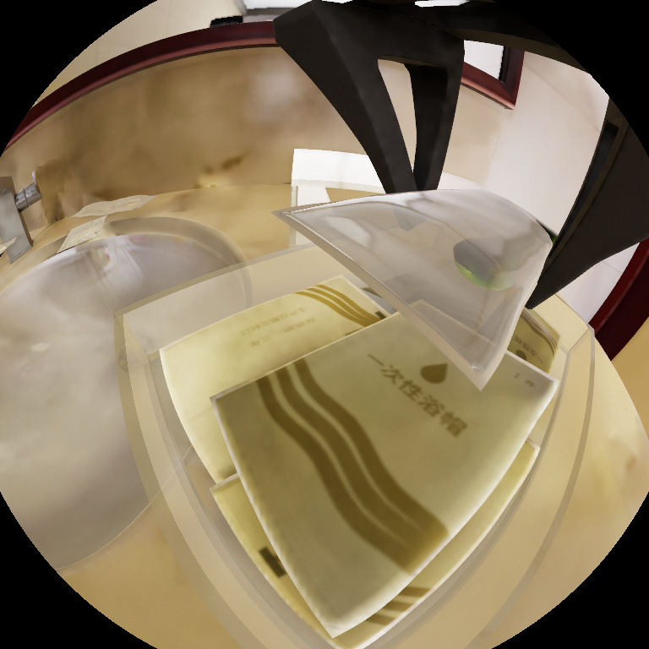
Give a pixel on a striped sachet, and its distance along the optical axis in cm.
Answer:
(406,463), 4.8 cm

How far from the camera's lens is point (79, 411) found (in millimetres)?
200

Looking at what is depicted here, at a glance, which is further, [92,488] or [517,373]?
[92,488]

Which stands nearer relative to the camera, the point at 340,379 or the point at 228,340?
the point at 340,379

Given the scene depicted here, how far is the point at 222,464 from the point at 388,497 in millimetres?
53

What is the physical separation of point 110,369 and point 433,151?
1.355ft

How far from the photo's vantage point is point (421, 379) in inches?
2.66

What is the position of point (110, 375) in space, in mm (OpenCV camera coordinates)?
(-299, 71, 256)

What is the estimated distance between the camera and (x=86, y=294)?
255mm

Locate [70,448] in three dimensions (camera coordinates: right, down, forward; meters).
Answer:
(-0.288, 0.141, 0.154)

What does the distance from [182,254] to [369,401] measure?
0.875 feet

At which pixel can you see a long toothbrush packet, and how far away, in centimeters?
(112,206), 21.2 centimeters

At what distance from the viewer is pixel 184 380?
0.280 feet

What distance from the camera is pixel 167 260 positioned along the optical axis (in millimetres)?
256

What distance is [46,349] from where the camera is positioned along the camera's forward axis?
0.208 meters

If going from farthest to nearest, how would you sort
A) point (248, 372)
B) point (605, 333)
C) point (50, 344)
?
point (605, 333) > point (50, 344) > point (248, 372)

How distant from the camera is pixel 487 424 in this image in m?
0.052

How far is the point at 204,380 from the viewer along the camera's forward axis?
0.084 metres
